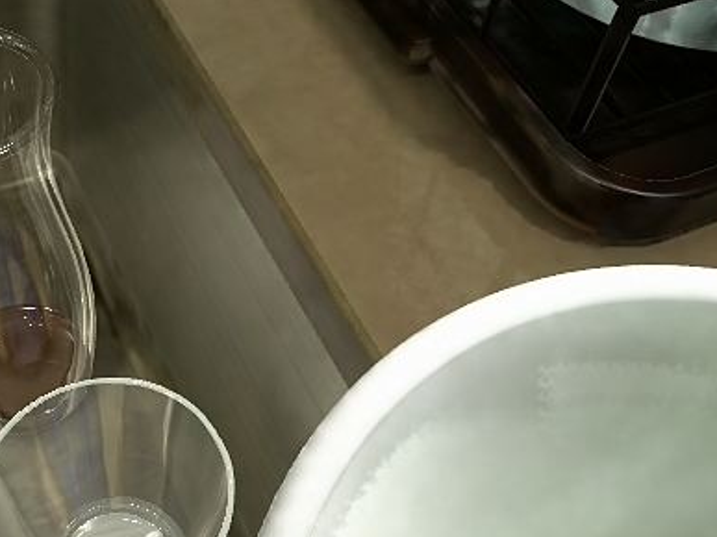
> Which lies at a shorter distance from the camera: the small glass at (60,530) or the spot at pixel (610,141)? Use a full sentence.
Looking at the small glass at (60,530) and the spot at pixel (610,141), what sits nearer the lens is the spot at pixel (610,141).
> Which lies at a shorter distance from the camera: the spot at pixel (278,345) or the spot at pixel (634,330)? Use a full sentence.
Looking at the spot at pixel (278,345) and the spot at pixel (634,330), what sits nearer the lens is the spot at pixel (634,330).
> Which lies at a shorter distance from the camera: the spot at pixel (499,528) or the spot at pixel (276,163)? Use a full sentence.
Looking at the spot at pixel (499,528) and the spot at pixel (276,163), what sits nearer the lens is the spot at pixel (499,528).
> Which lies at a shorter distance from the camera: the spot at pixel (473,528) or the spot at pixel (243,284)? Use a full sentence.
Looking at the spot at pixel (473,528) and the spot at pixel (243,284), what sits nearer the lens is the spot at pixel (473,528).
